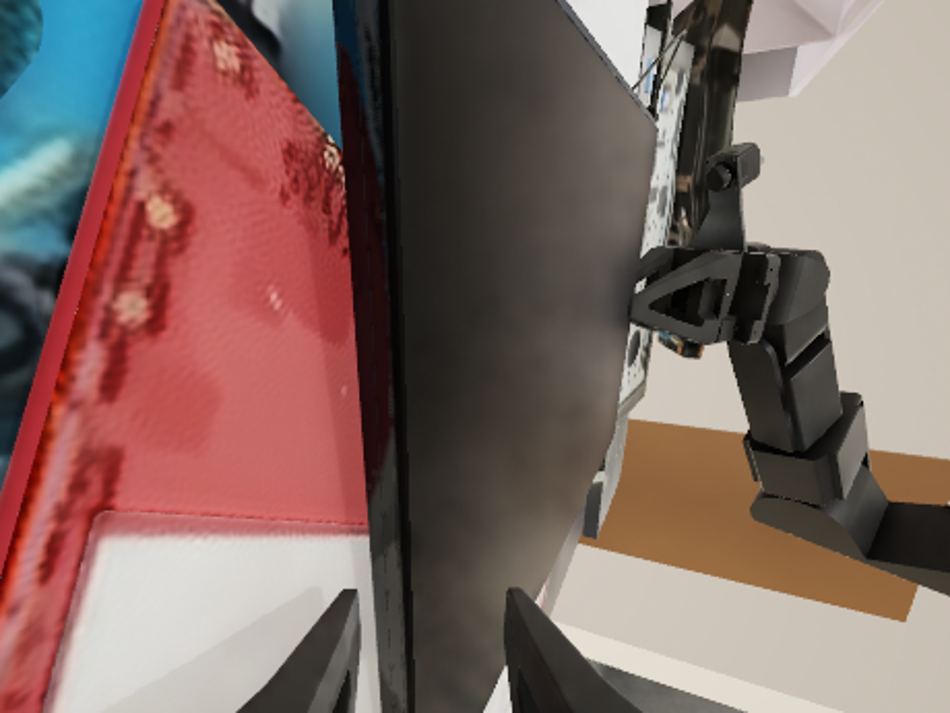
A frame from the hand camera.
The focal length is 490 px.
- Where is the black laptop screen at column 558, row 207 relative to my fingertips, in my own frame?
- That's 4.2 cm right, 7.5 cm up and 9.6 cm forward.
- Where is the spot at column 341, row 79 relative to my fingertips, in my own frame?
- That's 1.4 cm left, 9.6 cm up and 1.5 cm forward.
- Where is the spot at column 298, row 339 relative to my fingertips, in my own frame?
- That's 2.5 cm left, 5.5 cm up and 1.3 cm forward.
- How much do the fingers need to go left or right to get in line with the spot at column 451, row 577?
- It comes to 0.6 cm right.
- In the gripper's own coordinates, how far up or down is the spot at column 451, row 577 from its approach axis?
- The up/down offset of the spot at column 451, row 577 from the tool axis, in the gripper's frame, is 1.5 cm down.
